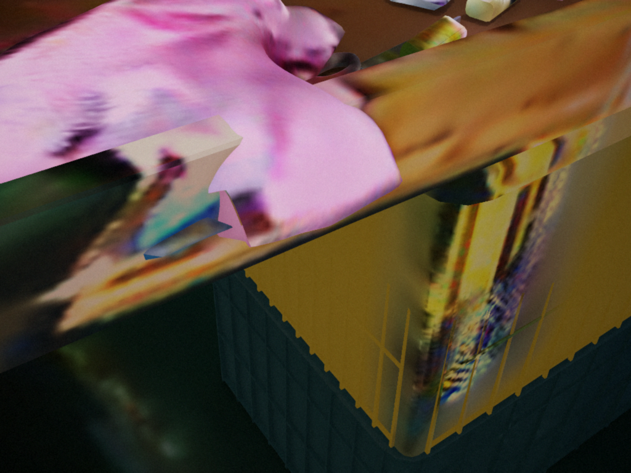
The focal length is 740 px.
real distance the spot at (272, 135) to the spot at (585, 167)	30 centimetres
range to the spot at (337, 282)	61 centimetres
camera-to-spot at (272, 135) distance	28 centimetres
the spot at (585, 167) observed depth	51 centimetres
